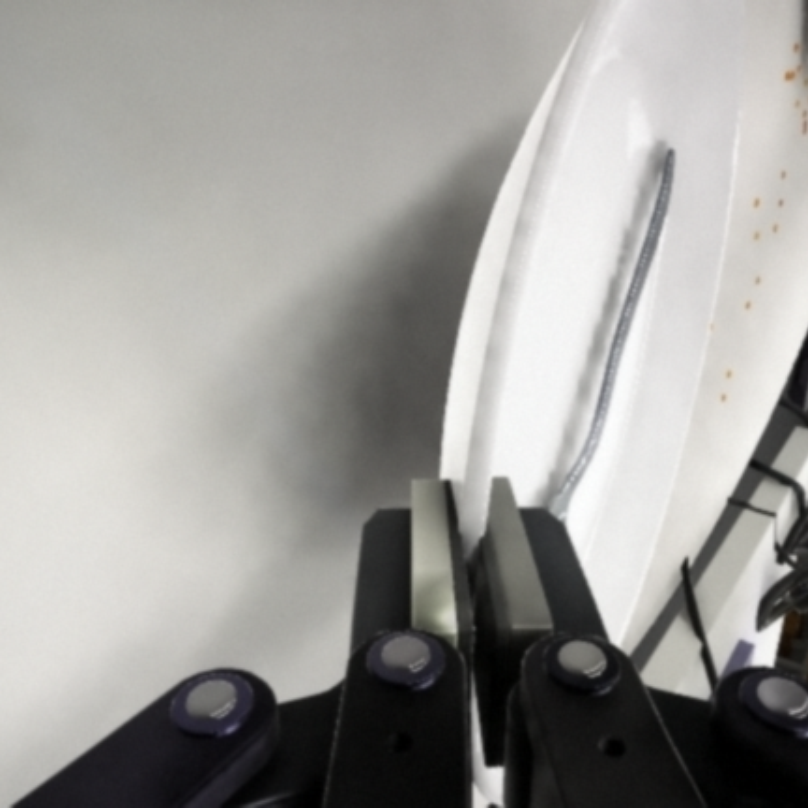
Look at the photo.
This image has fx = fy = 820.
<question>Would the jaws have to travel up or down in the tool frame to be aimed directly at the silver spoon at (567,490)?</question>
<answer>Down.</answer>
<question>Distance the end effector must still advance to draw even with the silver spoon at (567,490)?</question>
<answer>About 2.2 in.</answer>
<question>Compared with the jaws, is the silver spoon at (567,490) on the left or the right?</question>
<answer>Right.</answer>
